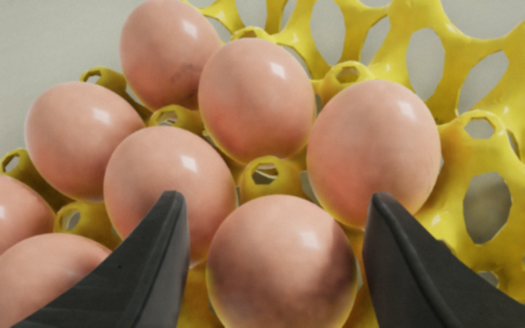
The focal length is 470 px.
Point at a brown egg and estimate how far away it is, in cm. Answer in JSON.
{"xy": [373, 115], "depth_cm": 12.7}
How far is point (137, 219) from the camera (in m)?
0.136
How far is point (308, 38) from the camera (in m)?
0.212
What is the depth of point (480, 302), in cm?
8.0
